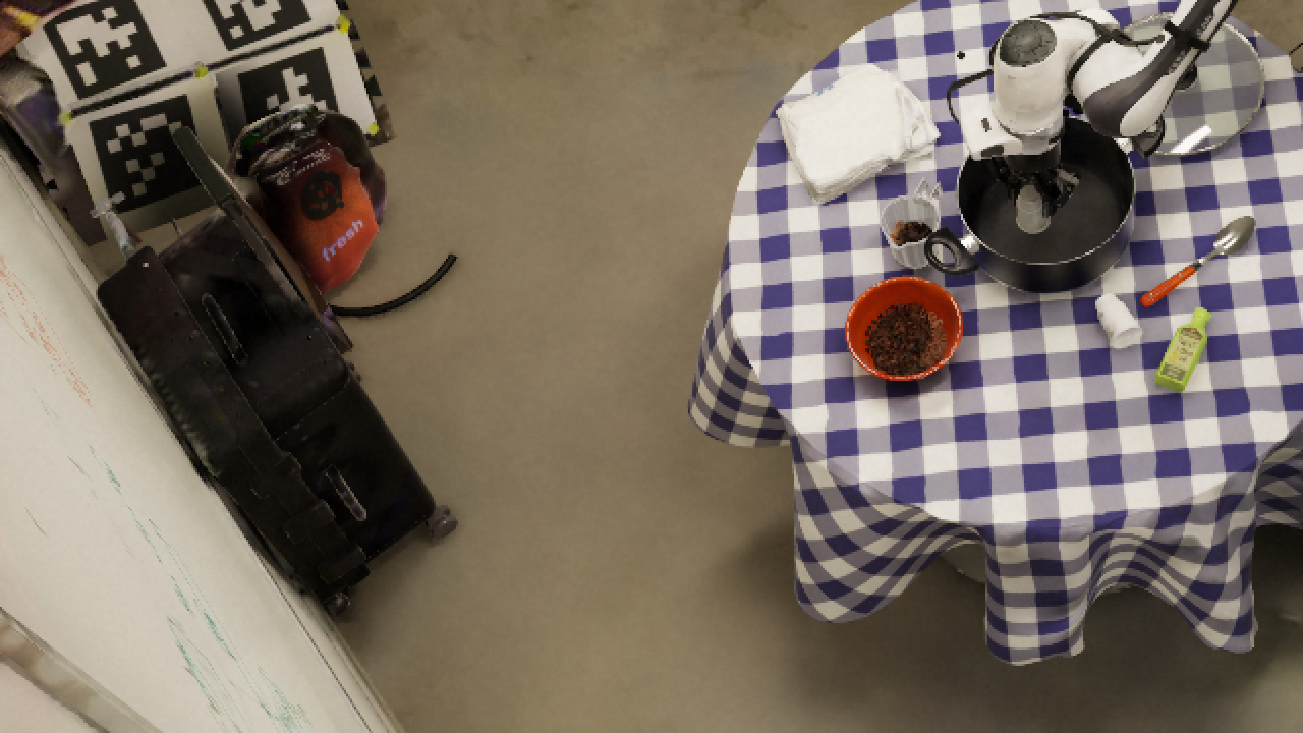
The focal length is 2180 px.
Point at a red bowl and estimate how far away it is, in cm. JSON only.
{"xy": [860, 316], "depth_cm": 306.6}
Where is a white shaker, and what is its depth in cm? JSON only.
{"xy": [1114, 314], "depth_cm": 298.4}
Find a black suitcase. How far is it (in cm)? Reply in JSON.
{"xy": [345, 463], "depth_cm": 356.9}
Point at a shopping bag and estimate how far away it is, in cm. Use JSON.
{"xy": [279, 174], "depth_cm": 389.4}
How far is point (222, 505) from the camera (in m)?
3.360
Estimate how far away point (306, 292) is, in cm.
397.9
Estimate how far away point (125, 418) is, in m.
2.945
